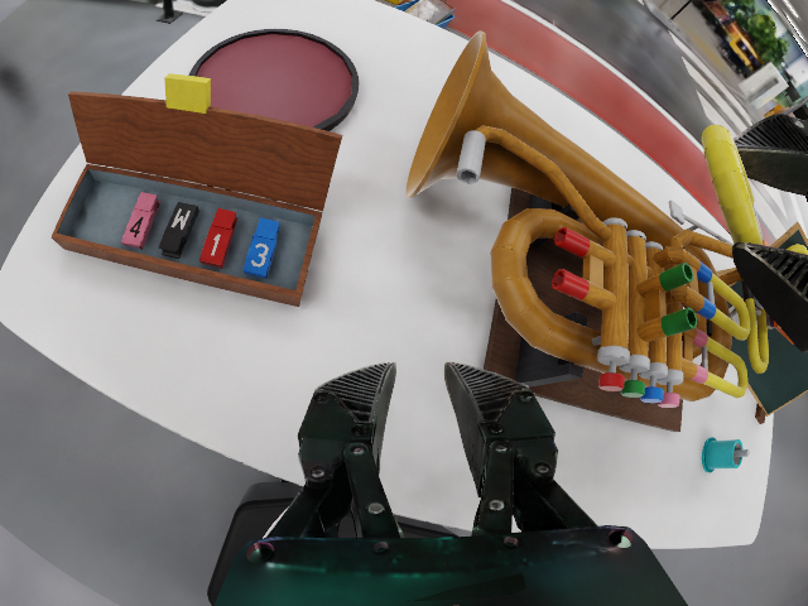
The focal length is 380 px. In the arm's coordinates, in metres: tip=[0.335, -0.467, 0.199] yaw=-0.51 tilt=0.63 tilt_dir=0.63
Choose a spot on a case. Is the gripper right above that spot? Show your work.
Case: at (143, 134)
Where the gripper would land: (369, 388)
Error right in the image ≈ -0.205 m
Error up in the image ≈ 0.170 m
Image right, in the arm's axes = (cos(yaw), sin(yaw)) = (cos(-0.51), sin(-0.51)) = (0.873, -0.488)
Image up, in the arm's axes = (-sin(yaw), cos(yaw)) = (0.488, 0.873)
Move = error right × image right + error up × image up = -0.205 × (0.873, -0.488) + 0.170 × (0.488, 0.873) = (-0.096, 0.248) m
New position = tip + move = (0.335, -0.467) + (-0.096, 0.248) = (0.239, -0.219) m
Distance to move = √((-0.096)² + 0.248²) = 0.266 m
Lined up (within 0.02 m)? 0.266 ≥ 0.02, so no
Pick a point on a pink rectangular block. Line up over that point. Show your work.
Pink rectangular block: at (142, 229)
Where the gripper would land: (369, 388)
Error right in the image ≈ -0.204 m
Error up in the image ≈ 0.112 m
Image right, in the arm's axes = (cos(yaw), sin(yaw)) = (cos(-0.51), sin(-0.51)) = (0.873, -0.488)
Image up, in the arm's axes = (-sin(yaw), cos(yaw)) = (0.488, 0.873)
Move = error right × image right + error up × image up = -0.204 × (0.873, -0.488) + 0.112 × (0.488, 0.873) = (-0.123, 0.197) m
New position = tip + move = (0.335, -0.467) + (-0.123, 0.197) = (0.212, -0.270) m
Distance to move = √((-0.123)² + 0.197²) = 0.232 m
Lined up to begin with (within 0.02 m)? 0.232 ≥ 0.02, so no
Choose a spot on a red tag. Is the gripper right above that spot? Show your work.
Red tag: at (217, 229)
Where the gripper would land: (369, 388)
Error right in the image ≈ -0.135 m
Error up in the image ≈ 0.117 m
Image right, in the arm's axes = (cos(yaw), sin(yaw)) = (cos(-0.51), sin(-0.51)) = (0.873, -0.488)
Image up, in the arm's axes = (-sin(yaw), cos(yaw)) = (0.488, 0.873)
Move = error right × image right + error up × image up = -0.135 × (0.873, -0.488) + 0.117 × (0.488, 0.873) = (-0.061, 0.168) m
New position = tip + move = (0.335, -0.467) + (-0.061, 0.168) = (0.274, -0.299) m
Distance to move = √((-0.061)² + 0.168²) = 0.179 m
Lined up (within 0.02 m)? 0.179 ≥ 0.02, so no
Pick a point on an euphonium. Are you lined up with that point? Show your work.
Euphonium: at (476, 135)
Where the gripper would land: (369, 388)
Error right in the image ≈ 0.038 m
Error up in the image ≈ 0.153 m
Image right, in the arm's axes = (cos(yaw), sin(yaw)) = (cos(-0.51), sin(-0.51)) = (0.873, -0.488)
Image up, in the arm's axes = (-sin(yaw), cos(yaw)) = (0.488, 0.873)
Move = error right × image right + error up × image up = 0.038 × (0.873, -0.488) + 0.153 × (0.488, 0.873) = (0.108, 0.115) m
New position = tip + move = (0.335, -0.467) + (0.108, 0.115) = (0.443, -0.352) m
Distance to move = √(0.108² + 0.115²) = 0.158 m
Lined up (within 0.02 m)? 0.158 ≥ 0.02, so no
